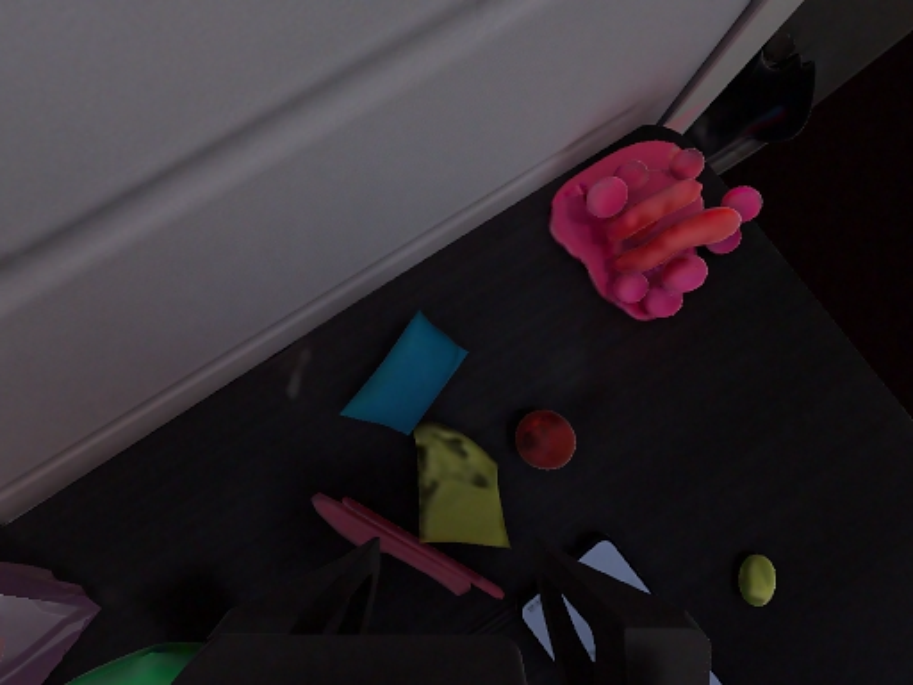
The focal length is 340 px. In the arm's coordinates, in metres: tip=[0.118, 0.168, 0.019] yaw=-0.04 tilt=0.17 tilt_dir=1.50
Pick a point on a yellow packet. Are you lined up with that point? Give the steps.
Yellow packet: at (462, 489)
Going straight down, the gripper lands at: (456, 519)
Offset right in the image ≈ 0.003 m
Offset up in the image ≈ 0.016 m
Image right, in the arm's axes = (cos(yaw), sin(yaw)) = (cos(-0.04), sin(-0.04)) = (0.999, -0.040)
Image up, in the arm's axes = (-sin(yaw), cos(yaw)) = (0.040, 0.999)
Move = offset right × image right + offset up × image up = 0.003 × (0.999, -0.040) + 0.016 × (0.040, 0.999) = (0.004, 0.016) m
Target = tip + move = (0.118, 0.168) + (0.004, 0.016) = (0.122, 0.184) m
Length of the move = √(0.004² + 0.016²) = 0.016 m
Lined up (within 0.02 m)? 0.016 < 0.02, so yes
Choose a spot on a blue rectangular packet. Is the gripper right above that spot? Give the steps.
Blue rectangular packet: at (409, 391)
Going straight down, the gripper lands at: (456, 519)
Offset right in the image ≈ -0.025 m
Offset up in the image ≈ 0.070 m
Image right, in the arm's axes = (cos(yaw), sin(yaw)) = (cos(-0.04), sin(-0.04)) = (0.999, -0.040)
Image up, in the arm's axes = (-sin(yaw), cos(yaw)) = (0.040, 0.999)
Move = offset right × image right + offset up × image up = -0.025 × (0.999, -0.040) + 0.070 × (0.040, 0.999) = (-0.022, 0.071) m
Target = tip + move = (0.118, 0.168) + (-0.022, 0.071) = (0.096, 0.239) m
Length of the move = √((-0.022)² + 0.071²) = 0.074 m
Lined up (within 0.02 m)? 0.074 ≥ 0.02, so no
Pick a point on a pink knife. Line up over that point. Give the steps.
Pink knife: at (345, 523)
Going straight down, the gripper lands at: (456, 519)
Offset right in the image ≈ -0.066 m
Offset up in the image ≈ -0.009 m
Image right, in the arm's axes = (cos(yaw), sin(yaw)) = (cos(-0.04), sin(-0.04)) = (0.999, -0.040)
Image up, in the arm's axes = (-sin(yaw), cos(yaw)) = (0.040, 0.999)
Move = offset right × image right + offset up × image up = -0.066 × (0.999, -0.040) + (-0.009) × (0.040, 0.999) = (-0.066, -0.006) m
Target = tip + move = (0.118, 0.168) + (-0.066, -0.006) = (0.052, 0.162) m
Length of the move = √((-0.066)² + (-0.006)²) = 0.066 m
Already lined up (within 0.02 m)? 0.066 ≥ 0.02, so no
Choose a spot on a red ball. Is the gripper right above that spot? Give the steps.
Red ball: at (550, 446)
Going straight down, the gripper lands at: (456, 519)
Offset right in the image ≈ 0.049 m
Offset up in the image ≈ 0.041 m
Image right, in the arm's axes = (cos(yaw), sin(yaw)) = (cos(-0.04), sin(-0.04)) = (0.999, -0.040)
Image up, in the arm's axes = (-sin(yaw), cos(yaw)) = (0.040, 0.999)
Move = offset right × image right + offset up × image up = 0.049 × (0.999, -0.040) + 0.041 × (0.040, 0.999) = (0.051, 0.039) m
Target = tip + move = (0.118, 0.168) + (0.051, 0.039) = (0.169, 0.207) m
Length of the move = √(0.051² + 0.039²) = 0.064 m
Lined up (within 0.02 m)? 0.064 ≥ 0.02, so no
